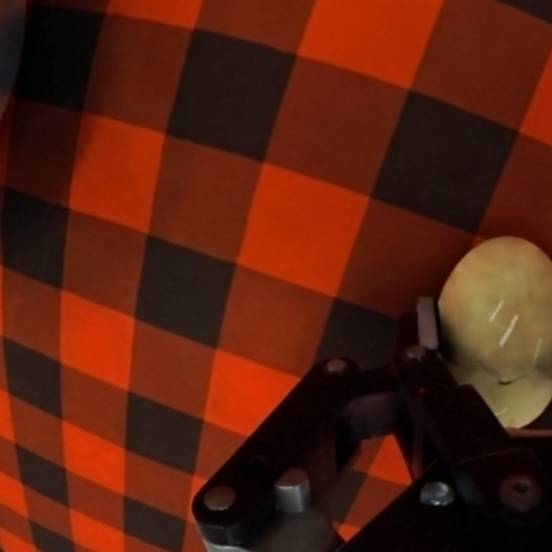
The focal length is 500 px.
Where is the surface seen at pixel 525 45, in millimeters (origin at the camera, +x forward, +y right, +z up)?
(139, 79, 79)

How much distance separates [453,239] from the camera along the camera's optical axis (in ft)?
0.55

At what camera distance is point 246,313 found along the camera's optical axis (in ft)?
0.66

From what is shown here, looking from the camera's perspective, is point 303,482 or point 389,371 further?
point 389,371

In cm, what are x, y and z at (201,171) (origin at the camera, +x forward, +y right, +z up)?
(18.4, -2.9, 3.9)

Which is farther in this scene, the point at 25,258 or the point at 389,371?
the point at 25,258

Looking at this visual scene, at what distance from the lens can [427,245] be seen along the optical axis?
172 millimetres

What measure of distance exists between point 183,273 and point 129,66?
0.278 feet

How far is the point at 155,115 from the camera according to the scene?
7.12 inches

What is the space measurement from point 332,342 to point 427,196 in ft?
0.23

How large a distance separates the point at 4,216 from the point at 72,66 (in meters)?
0.08

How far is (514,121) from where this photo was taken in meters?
0.15

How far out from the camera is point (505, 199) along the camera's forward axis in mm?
159

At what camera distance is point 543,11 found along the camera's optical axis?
13.3 centimetres

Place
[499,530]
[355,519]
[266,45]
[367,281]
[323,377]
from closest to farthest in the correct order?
[499,530], [323,377], [266,45], [367,281], [355,519]

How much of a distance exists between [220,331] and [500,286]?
0.12 metres

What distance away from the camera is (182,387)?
0.22 m

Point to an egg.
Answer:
(485, 318)
